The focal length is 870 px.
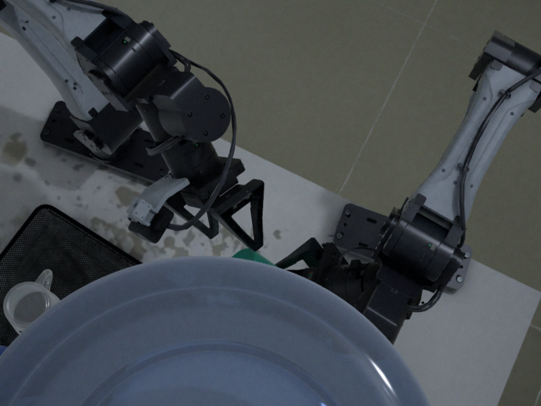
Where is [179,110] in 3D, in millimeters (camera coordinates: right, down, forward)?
(-92, -93, 883)

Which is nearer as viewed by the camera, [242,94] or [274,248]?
[274,248]

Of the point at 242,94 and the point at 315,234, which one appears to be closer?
the point at 315,234

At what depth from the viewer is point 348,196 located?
2085mm

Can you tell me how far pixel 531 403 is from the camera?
1.959 m

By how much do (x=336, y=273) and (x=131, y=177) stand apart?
0.416m

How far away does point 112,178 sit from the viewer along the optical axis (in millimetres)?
1308

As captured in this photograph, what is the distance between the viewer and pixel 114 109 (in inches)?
45.93

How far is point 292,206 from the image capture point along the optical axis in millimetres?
1311

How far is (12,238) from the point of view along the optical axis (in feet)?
4.048

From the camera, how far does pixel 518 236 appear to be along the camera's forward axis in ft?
6.822

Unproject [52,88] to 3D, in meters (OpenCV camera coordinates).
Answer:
(-0.337, -0.177, 1.347)

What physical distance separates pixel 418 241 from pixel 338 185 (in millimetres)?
1161

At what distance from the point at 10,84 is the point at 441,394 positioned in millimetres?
793

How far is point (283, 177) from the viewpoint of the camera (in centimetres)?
132.4

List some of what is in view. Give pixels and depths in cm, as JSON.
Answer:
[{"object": "black mesh tray", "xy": [24, 268], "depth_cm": 125.2}]

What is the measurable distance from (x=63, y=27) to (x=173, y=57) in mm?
120

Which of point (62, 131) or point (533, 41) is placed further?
point (533, 41)
